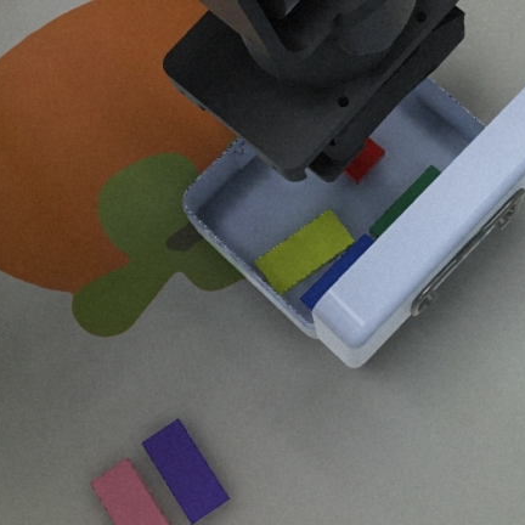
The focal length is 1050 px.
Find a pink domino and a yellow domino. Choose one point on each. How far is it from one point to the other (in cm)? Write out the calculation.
Pink domino: at (134, 508), depth ≈ 48.0 cm
Yellow domino: at (297, 267), depth ≈ 49.7 cm
Difference across the image ≈ 13.3 cm
Depth difference = 49.7 - 48.0 = 1.7 cm
Straight-line distance = √(difference across the image² + depth difference²) = √(13.3² + 1.7²) = 13.4 cm
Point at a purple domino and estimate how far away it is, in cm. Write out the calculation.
Position in the image: (191, 480)
Edges: (160, 430), (212, 512)
Size in pixels = √((212 - 160)² + (512 - 430)²) = 97 px
Physical size ≈ 4.5 cm
Distance = focal length · physical size / size in pixels = 1050 · 4.5 / 97 = 48.7 cm
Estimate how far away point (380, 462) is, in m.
0.487
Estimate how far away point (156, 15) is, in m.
0.542
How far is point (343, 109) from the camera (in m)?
0.352
